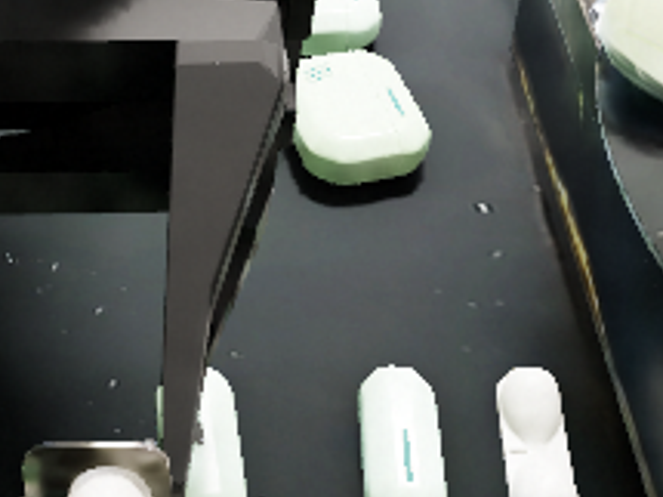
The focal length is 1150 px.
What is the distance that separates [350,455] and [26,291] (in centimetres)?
11.7

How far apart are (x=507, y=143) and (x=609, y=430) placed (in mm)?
126

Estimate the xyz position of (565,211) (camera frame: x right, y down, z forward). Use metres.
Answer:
(0.076, -0.012, 0.385)

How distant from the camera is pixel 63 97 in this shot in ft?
0.70

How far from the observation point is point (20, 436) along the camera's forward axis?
0.32 m

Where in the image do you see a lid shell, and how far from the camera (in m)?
(399,405), 0.313 m

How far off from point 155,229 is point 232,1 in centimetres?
17.8

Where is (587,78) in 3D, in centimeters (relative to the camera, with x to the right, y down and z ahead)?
(7.7, -5.1, 35.9)

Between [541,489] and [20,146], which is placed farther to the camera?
[541,489]

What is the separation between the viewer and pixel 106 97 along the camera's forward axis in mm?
216

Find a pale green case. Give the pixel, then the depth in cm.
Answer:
(374, 106), 39.7 cm

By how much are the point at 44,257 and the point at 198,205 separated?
183 mm

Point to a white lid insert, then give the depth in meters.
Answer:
(541, 467), 0.305 meters

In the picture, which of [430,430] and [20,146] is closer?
[20,146]

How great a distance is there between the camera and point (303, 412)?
328 millimetres

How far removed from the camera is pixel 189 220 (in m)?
0.20

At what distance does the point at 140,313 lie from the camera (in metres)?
0.35

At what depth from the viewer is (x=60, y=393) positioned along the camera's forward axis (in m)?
0.33

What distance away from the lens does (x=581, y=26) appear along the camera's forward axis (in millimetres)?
365
